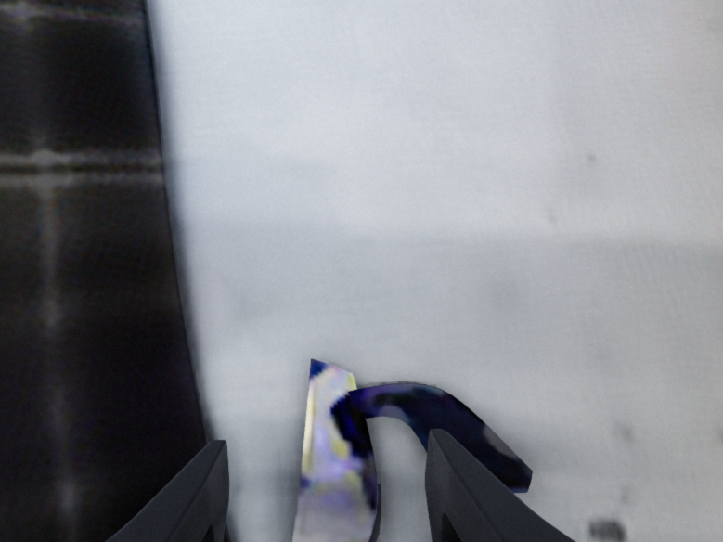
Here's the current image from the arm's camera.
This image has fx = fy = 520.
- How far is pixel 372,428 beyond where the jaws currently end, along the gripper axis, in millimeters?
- 20 millimeters.
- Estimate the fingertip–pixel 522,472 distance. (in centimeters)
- 4.9 centimeters.
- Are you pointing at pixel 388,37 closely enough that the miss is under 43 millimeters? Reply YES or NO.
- NO.
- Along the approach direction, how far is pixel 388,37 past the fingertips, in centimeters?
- 9.1 centimeters.
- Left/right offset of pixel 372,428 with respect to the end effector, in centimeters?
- Right by 1.1 centimeters.
